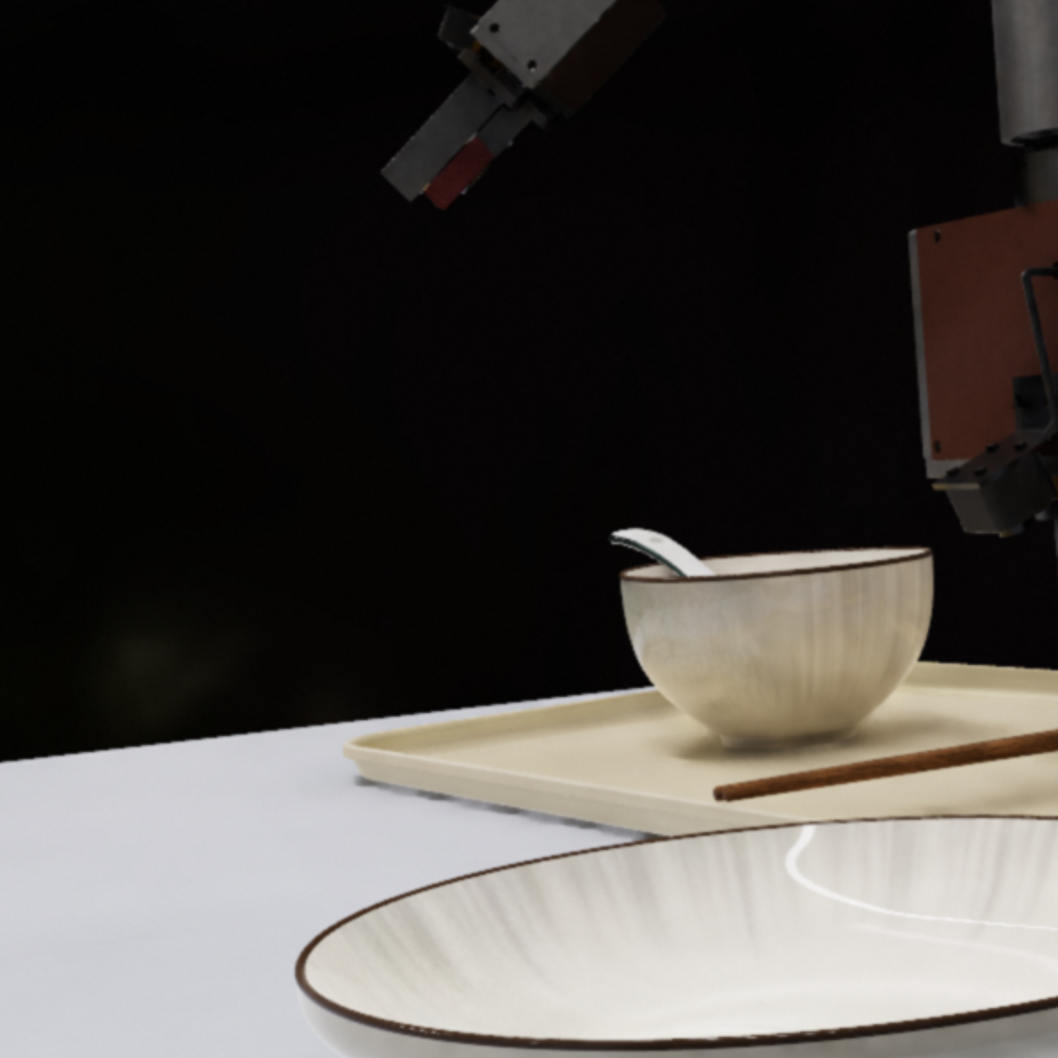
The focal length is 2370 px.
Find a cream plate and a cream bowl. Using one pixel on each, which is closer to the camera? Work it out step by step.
Cream plate: at (916, 994), depth ≈ 46.8 cm
Cream bowl: at (815, 657), depth ≈ 83.3 cm
Compare the depths: 46.8 < 83.3
Answer: cream plate
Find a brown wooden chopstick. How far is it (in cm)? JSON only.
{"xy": [879, 772], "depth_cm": 69.5}
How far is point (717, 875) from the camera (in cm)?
52.0
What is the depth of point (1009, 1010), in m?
0.354
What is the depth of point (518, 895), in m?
0.499
